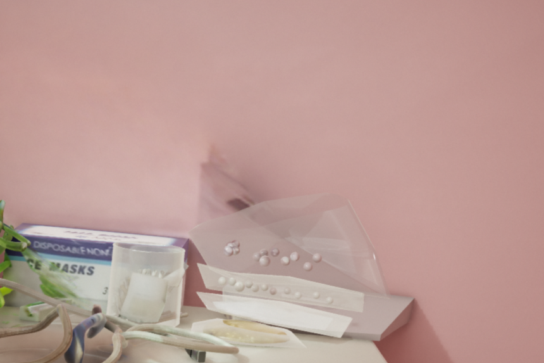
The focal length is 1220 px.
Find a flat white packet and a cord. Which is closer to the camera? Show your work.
Flat white packet: pixel (227, 305), depth ≈ 130.9 cm
Cord: pixel (152, 335), depth ≈ 110.6 cm
Depths: 110.6 < 130.9
Closer to the camera: cord
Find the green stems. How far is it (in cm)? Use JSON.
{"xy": [16, 246], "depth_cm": 123.7}
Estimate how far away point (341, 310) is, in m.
1.420
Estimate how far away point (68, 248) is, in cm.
133.3
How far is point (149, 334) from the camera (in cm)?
110.5
